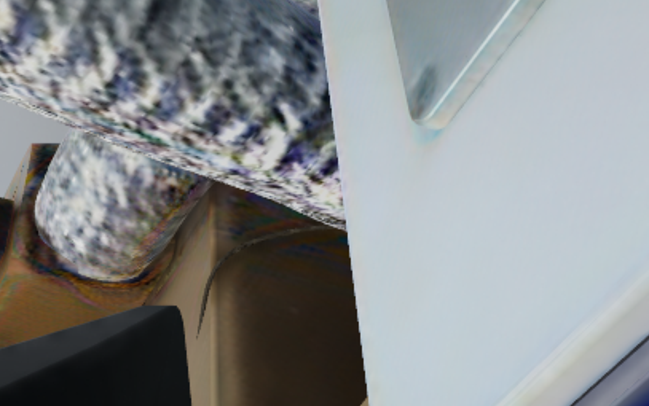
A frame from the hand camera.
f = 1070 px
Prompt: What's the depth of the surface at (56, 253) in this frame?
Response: 91.0 centimetres.

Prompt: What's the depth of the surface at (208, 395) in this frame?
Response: 77.7 centimetres.

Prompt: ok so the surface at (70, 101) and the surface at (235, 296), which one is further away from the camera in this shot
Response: The surface at (235, 296).

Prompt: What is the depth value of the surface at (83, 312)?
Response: 97.0 centimetres.

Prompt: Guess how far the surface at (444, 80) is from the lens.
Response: 27.5 centimetres.

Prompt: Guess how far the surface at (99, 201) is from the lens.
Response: 85.9 centimetres.

